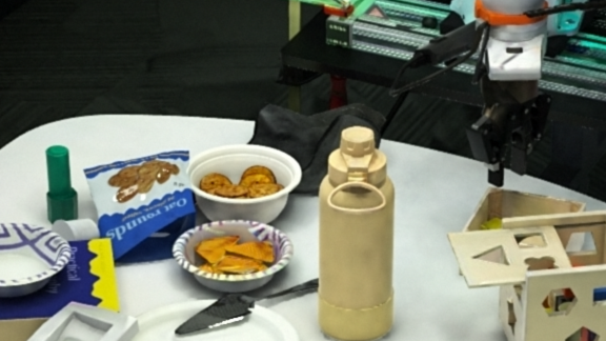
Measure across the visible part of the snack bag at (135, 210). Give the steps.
Physical size ≈ 12.6 cm
Opposite edges: (99, 218), (192, 200)
Size in the image = √((192 − 99)² + (218 − 200)²) = 95 px
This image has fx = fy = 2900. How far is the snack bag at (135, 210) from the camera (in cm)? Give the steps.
Depth = focal length × physical size ÷ size in the image = 2900 × 12.6 ÷ 95 = 384.6 cm
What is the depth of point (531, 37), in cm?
355.6
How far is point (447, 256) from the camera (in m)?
3.735
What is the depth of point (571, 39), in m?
3.989
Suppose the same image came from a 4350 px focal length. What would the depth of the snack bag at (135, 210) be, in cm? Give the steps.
Depth = focal length × physical size ÷ size in the image = 4350 × 12.6 ÷ 95 = 576.9 cm
